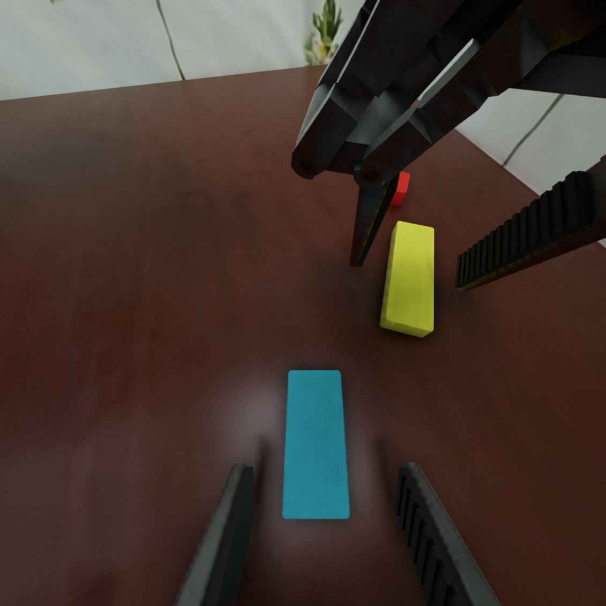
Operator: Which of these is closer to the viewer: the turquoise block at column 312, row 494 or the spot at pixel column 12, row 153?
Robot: The turquoise block at column 312, row 494 is in front.
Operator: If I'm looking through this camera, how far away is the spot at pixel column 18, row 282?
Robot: Depth: 162 mm.
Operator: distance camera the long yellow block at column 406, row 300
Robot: That's 133 mm.
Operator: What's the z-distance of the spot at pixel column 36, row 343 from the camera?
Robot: It's 141 mm away.
